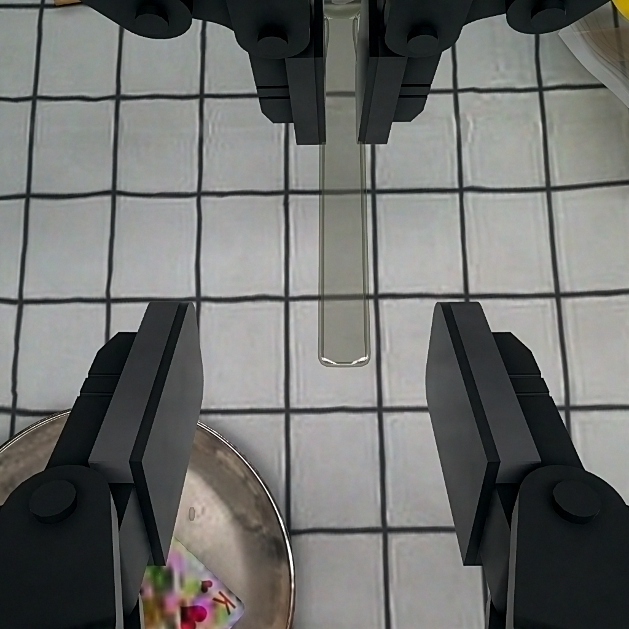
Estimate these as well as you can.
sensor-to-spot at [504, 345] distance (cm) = 10.4
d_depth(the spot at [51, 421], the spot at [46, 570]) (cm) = 18.7
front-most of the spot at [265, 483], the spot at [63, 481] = spot at [63, 481]
